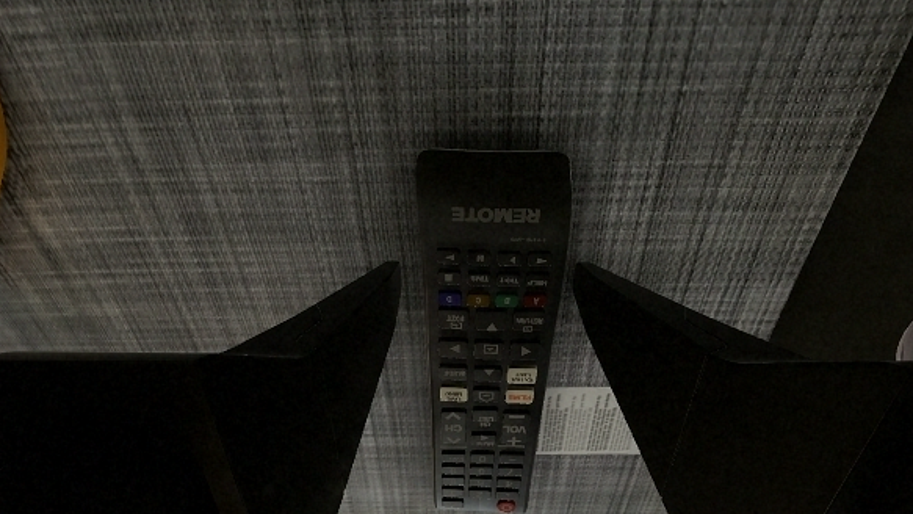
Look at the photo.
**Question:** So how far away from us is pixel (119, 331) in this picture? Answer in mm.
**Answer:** 131 millimeters

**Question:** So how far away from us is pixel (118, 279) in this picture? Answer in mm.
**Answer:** 122 millimeters

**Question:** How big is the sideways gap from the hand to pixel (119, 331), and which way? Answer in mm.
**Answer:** Left: 143 millimeters

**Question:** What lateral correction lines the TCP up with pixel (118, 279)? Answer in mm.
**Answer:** Left: 134 millimeters

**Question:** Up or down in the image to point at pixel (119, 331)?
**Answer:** Down

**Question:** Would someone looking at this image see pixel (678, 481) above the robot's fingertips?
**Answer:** No

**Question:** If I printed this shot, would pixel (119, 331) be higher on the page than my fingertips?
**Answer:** No

